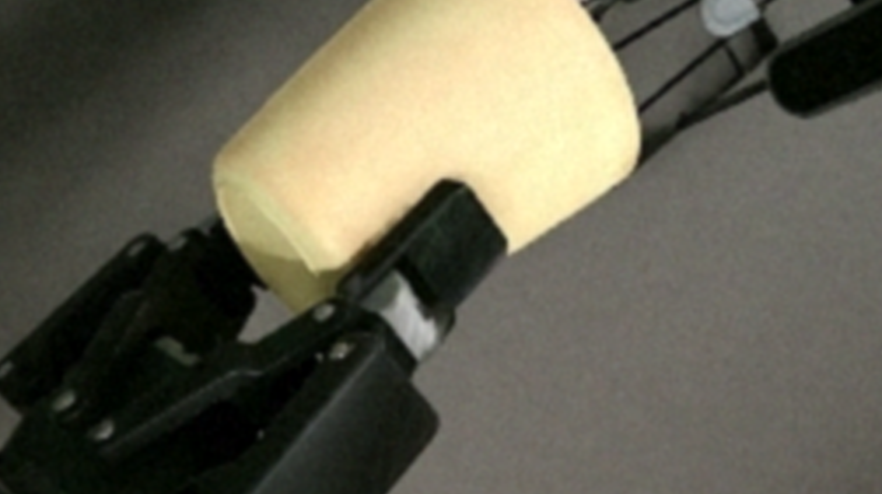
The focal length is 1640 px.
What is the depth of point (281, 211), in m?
0.368
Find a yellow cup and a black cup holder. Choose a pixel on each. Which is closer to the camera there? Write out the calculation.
Yellow cup: at (544, 78), depth ≈ 37.1 cm
Black cup holder: at (726, 5), depth ≈ 64.4 cm
Comparison: 37.1 < 64.4
Answer: yellow cup
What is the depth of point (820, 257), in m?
0.837
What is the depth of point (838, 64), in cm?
50.9
